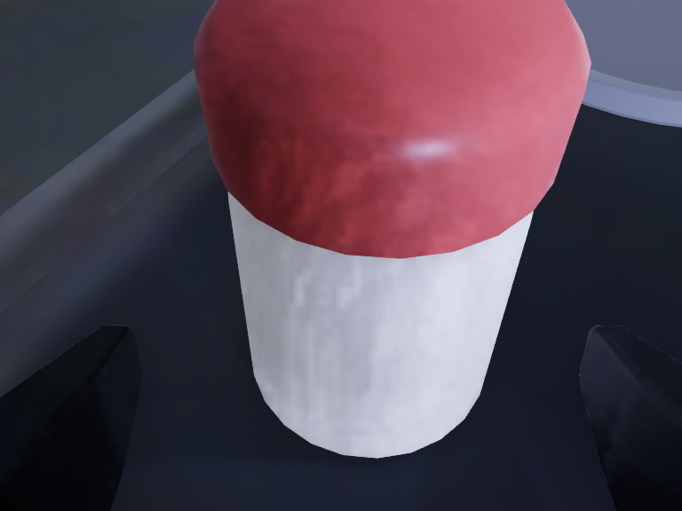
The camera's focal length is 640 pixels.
Q1. Is the separation between the point at (645, 394) and the camera under 6.4 inches? Yes or no?
A1. Yes

Q2. Camera-to-point at (564, 147) range in inches?
A2. 2.7

Q3. What depth would a depth sensor at the camera report for the point at (555, 17) in inches?
A3. 2.5

Q4. Is it more than 2 inches from the camera to the point at (318, 300)? Yes or no?
A4. Yes

Q5. From this vantage point, how far off is the point at (420, 225) in inches?
A5. 2.4

Q6. Please compute the straight-line distance between the point at (645, 394) and the point at (564, 147). Answer in inches.
A6. 1.2

Q7. distance from camera to the point at (250, 236) in inches?
A7. 3.0

